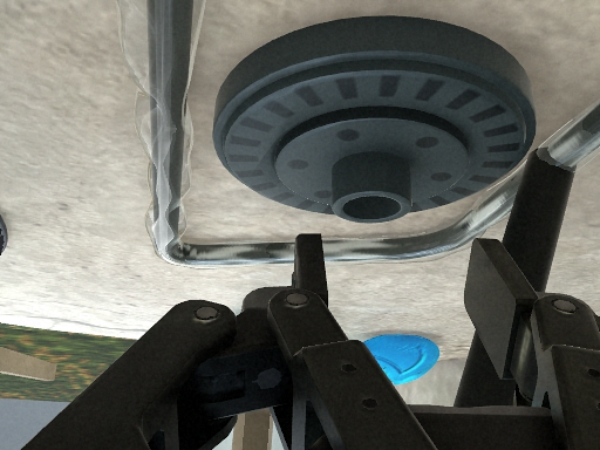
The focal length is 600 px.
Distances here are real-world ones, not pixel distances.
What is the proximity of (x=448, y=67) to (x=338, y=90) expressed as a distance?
0.034m

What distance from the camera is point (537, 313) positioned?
12.3cm

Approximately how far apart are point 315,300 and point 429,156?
0.113 metres

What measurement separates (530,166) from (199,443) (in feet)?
0.601

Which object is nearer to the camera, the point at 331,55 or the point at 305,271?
the point at 305,271

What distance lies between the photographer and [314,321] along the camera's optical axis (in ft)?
0.381

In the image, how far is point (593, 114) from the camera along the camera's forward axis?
0.219 meters

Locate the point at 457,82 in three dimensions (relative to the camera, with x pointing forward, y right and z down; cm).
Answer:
(18.5, 4.9, -4.4)

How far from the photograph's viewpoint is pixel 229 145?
22.4 cm

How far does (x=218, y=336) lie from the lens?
114 mm

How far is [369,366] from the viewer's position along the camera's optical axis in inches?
3.81

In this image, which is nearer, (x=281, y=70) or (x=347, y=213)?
(x=281, y=70)

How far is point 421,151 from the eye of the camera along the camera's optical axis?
216mm

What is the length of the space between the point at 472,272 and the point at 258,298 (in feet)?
0.214

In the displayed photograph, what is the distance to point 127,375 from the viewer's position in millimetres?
99

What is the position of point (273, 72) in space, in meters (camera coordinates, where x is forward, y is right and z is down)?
(0.189, -0.008, -0.048)

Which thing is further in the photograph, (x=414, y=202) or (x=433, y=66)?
(x=414, y=202)

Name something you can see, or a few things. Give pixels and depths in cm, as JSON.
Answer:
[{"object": "fan stand", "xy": [163, 83], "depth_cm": 19.2}]
